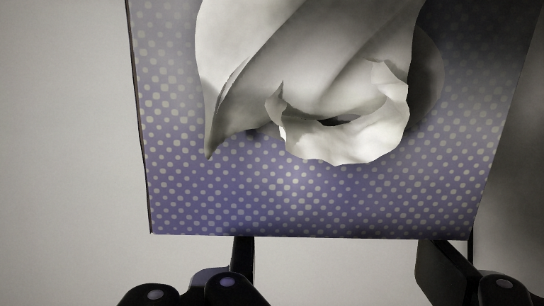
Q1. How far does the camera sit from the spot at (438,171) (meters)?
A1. Estimated at 0.132 m.

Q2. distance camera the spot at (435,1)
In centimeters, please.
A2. It's about 10.9 cm away.

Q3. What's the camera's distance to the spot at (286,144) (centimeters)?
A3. About 10.3 cm from the camera.

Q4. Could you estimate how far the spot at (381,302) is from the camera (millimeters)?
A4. Somewhere near 333 mm.

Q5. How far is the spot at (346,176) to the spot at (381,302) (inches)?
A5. 9.5 in

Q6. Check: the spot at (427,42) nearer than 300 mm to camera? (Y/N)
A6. Y

